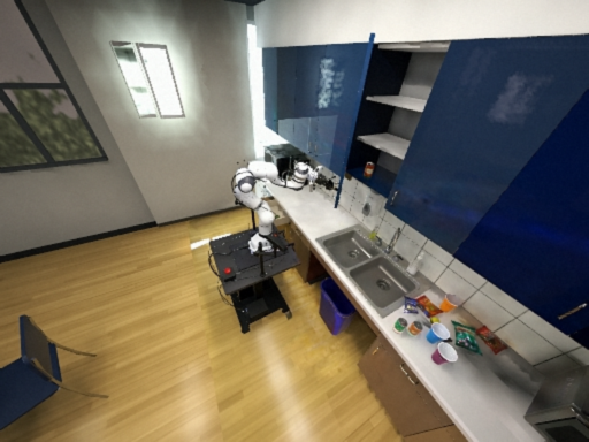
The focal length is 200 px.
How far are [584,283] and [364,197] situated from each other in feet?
4.625

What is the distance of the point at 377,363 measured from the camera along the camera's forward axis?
4.826 ft

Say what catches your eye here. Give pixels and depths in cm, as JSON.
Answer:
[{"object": "cupboard door", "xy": [289, 76], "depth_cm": 193.3}, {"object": "cabinet door", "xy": [532, 82], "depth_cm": 65.6}, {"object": "red snack bag", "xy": [483, 330], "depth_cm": 125.4}]

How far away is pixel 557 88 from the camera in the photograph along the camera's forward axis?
2.021 ft

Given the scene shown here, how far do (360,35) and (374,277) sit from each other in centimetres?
171.2

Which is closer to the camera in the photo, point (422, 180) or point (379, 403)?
point (422, 180)

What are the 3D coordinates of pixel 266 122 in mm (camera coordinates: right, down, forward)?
(-389, -1356, 2741)

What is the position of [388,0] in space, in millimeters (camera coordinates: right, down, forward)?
(470, -1104, 996)

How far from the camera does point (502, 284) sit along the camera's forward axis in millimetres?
867

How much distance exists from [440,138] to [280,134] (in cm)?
187.0

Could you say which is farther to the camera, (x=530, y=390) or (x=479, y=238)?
(x=530, y=390)

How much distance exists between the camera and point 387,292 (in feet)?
5.304

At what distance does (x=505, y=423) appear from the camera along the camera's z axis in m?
0.954

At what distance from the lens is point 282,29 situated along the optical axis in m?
1.863

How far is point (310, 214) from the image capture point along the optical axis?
2.178m

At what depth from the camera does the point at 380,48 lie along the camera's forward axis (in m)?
1.142

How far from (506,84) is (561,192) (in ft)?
1.363

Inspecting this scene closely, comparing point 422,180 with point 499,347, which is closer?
point 422,180
